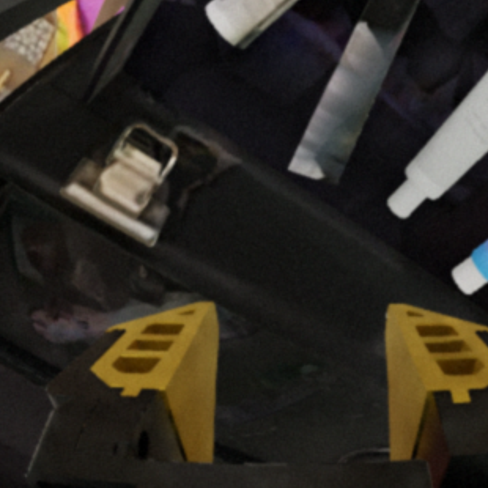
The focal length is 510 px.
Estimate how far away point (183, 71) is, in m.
0.29
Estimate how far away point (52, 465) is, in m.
0.07
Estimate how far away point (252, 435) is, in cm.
42.3
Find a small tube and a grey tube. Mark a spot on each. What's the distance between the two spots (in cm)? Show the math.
Small tube: pixel (262, 5), depth ≈ 24.0 cm
Grey tube: pixel (317, 144), depth ≈ 31.1 cm
Difference in the image plane ≈ 6.7 cm
Depth difference = 31.1 - 24.0 = 7.1 cm
Straight-line distance = √(difference in the image plane² + depth difference²) = √(6.7² + 7.1²) = 9.8 cm
